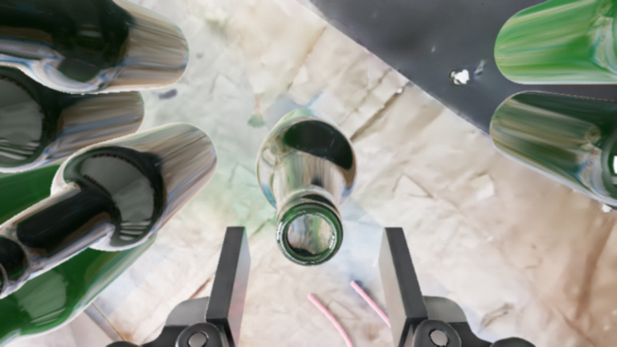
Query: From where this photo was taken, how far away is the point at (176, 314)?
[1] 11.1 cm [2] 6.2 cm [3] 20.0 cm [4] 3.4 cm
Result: [1]
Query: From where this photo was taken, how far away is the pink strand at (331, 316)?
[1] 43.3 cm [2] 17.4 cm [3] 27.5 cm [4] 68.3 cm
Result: [1]
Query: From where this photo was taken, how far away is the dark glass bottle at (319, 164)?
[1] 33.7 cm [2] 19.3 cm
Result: [2]
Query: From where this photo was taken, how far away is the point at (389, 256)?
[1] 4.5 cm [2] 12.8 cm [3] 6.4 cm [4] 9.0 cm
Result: [2]
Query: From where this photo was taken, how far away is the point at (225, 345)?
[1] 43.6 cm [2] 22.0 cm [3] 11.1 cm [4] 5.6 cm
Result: [3]
